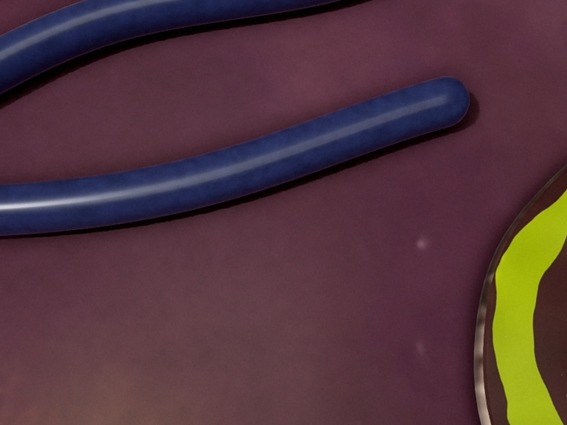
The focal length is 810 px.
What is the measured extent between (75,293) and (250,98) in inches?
2.31

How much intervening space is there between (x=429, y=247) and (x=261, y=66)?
57 mm

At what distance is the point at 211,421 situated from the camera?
16.6cm

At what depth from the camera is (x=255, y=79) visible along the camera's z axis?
7.43 inches

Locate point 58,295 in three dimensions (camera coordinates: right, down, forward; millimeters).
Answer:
(-48, 18, 174)

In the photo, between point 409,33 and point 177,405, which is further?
point 409,33

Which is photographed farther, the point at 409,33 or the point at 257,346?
the point at 409,33

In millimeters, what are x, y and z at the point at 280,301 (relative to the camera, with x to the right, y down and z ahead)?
(-1, 19, 173)

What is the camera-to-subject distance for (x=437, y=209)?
179 millimetres

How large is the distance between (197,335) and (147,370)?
0.041 ft

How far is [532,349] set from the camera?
0.532 ft

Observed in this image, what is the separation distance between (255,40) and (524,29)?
0.209ft

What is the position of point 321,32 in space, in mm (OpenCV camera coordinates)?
(9, -43, 192)

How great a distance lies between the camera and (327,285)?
0.17 meters

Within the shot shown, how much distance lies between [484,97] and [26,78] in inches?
4.12

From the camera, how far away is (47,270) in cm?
17.6

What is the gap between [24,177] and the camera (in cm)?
18.2

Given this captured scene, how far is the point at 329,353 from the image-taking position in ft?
0.56

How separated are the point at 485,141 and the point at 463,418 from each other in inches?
2.41

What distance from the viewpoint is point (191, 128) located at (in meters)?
0.18
